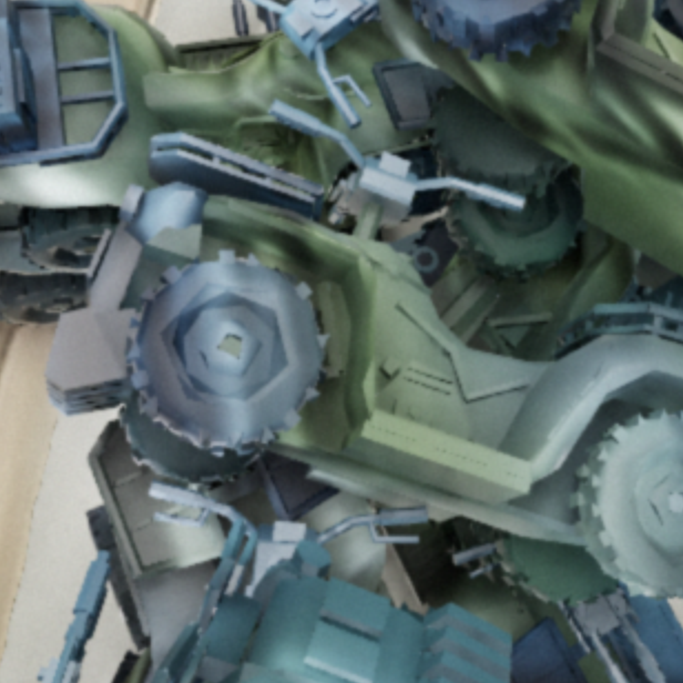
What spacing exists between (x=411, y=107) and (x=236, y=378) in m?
0.142

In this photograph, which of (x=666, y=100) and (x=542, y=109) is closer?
(x=666, y=100)

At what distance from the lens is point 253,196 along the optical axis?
0.930ft

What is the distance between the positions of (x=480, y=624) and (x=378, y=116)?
0.608 ft

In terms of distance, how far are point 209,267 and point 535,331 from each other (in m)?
0.138

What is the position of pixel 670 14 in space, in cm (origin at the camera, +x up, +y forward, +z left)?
(11.2, 36.9, -11.3)

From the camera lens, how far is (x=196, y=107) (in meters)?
0.377

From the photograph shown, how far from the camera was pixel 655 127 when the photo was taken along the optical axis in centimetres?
26.6

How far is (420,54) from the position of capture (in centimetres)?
33.0

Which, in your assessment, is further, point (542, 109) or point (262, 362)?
point (542, 109)

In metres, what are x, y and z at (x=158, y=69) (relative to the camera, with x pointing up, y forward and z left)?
(0.093, 0.385, 0.062)

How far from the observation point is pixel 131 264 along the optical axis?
28.1cm

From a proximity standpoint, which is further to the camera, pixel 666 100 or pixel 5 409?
pixel 5 409

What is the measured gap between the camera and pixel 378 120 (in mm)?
366

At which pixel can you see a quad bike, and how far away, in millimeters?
[262,313], 262 millimeters

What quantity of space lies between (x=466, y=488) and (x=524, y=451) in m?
0.017

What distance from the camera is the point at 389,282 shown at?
0.297m

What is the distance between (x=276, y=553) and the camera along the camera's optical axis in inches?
11.79
